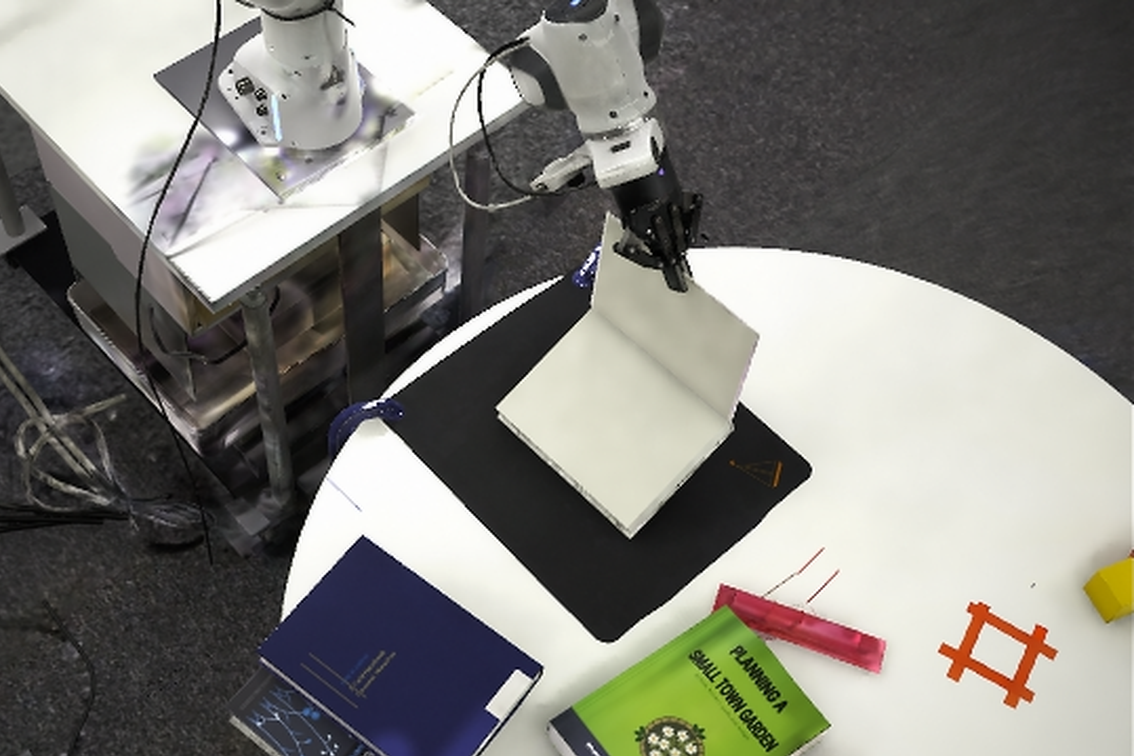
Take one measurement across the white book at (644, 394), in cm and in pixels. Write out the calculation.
Real span ≈ 23.5 cm
Edges: (567, 332), (713, 450)
Span in the image = √((713 − 567)² + (450 − 332)²) = 188 px
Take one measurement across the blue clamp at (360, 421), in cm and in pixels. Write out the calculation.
Real span ≈ 10.3 cm
Edges: (328, 444), (393, 400)
Span in the image = √((393 − 328)² + (444 − 400)²) = 78 px
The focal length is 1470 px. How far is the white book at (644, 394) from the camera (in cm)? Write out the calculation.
Depth = focal length × real span / span in the image = 1470 × 23.5 / 188 = 183.8 cm
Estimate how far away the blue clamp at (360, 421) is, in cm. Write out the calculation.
Depth = focal length × real span / span in the image = 1470 × 10.3 / 78 = 194.1 cm
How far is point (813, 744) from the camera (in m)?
1.640
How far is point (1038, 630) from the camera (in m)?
1.732
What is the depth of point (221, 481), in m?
2.574
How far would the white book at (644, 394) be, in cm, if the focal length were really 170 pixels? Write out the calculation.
Depth = focal length × real span / span in the image = 170 × 23.5 / 188 = 21.2 cm
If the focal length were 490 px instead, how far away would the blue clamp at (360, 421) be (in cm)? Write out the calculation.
Depth = focal length × real span / span in the image = 490 × 10.3 / 78 = 64.7 cm
